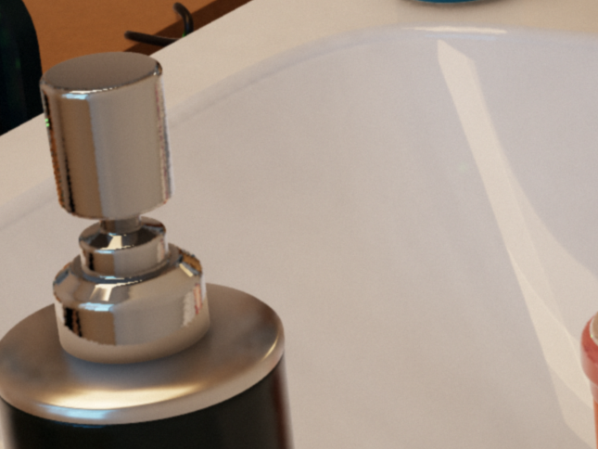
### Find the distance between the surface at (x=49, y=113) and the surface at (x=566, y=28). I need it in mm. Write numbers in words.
Five hundred eighty-three millimetres

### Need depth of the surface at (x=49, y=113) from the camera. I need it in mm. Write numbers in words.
Five hundred twenty millimetres

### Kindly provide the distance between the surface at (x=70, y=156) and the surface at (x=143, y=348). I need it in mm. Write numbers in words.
Forty-four millimetres

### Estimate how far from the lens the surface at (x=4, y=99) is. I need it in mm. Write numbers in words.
One thousand two hundred eight millimetres

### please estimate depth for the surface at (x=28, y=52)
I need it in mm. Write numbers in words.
One thousand one hundred eighty-six millimetres

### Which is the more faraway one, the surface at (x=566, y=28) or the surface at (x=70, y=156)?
The surface at (x=566, y=28)

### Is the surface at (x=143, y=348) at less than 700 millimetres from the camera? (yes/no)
Yes

